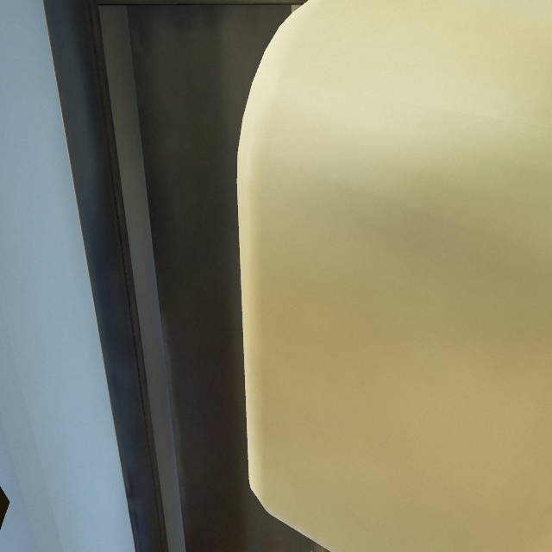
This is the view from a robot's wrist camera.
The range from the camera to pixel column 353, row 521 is 14 centimeters.
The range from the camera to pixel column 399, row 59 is 9 centimeters.
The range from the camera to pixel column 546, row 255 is 8 centimeters.
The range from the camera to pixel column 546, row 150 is 8 centimeters.
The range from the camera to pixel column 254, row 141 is 10 centimeters.
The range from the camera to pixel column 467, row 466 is 11 centimeters.
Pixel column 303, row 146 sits 9 centimeters from the camera.
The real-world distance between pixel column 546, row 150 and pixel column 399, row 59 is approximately 2 centimeters.
